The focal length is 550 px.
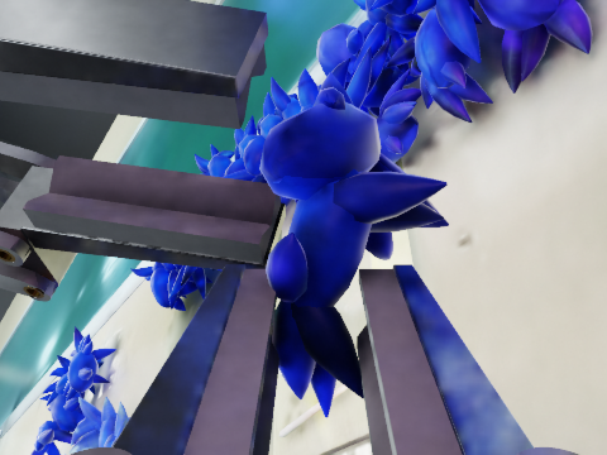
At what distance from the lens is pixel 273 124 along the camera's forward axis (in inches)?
13.50

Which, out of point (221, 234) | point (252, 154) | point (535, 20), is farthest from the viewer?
point (252, 154)

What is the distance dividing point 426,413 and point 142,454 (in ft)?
0.12

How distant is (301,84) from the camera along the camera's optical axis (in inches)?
12.47

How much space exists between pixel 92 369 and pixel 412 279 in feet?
1.83

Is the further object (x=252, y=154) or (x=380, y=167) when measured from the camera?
(x=252, y=154)

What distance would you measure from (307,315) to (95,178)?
0.236ft

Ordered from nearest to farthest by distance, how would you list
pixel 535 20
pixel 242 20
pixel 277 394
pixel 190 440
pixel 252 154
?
1. pixel 190 440
2. pixel 242 20
3. pixel 535 20
4. pixel 277 394
5. pixel 252 154

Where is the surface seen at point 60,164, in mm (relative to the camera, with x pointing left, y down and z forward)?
(65, -17, 147)

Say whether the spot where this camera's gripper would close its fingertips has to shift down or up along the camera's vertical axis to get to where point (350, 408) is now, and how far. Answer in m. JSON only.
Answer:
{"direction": "down", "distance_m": 0.062}

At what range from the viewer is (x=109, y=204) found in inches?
5.57

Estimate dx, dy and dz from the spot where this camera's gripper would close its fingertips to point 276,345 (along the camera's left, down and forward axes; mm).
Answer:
(9, 6, -5)

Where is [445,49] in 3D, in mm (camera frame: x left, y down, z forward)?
(-60, -75, 230)

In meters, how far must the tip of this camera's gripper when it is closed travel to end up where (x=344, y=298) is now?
0.16

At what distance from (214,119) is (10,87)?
40 millimetres

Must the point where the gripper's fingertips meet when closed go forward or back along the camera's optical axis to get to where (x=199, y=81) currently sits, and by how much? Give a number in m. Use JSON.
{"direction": "back", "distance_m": 0.028}

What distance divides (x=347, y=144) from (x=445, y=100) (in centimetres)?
14.4

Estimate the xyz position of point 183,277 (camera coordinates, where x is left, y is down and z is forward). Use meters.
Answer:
(0.090, 0.038, 0.412)

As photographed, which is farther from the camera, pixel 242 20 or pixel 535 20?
pixel 535 20

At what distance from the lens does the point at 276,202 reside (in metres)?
0.14

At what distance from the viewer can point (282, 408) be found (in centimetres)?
28.9

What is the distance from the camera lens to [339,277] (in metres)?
0.11

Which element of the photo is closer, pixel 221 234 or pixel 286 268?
pixel 286 268

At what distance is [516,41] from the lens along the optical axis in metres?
0.22

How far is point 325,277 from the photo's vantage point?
109mm

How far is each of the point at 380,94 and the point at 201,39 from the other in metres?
0.21

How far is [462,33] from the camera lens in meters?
0.22
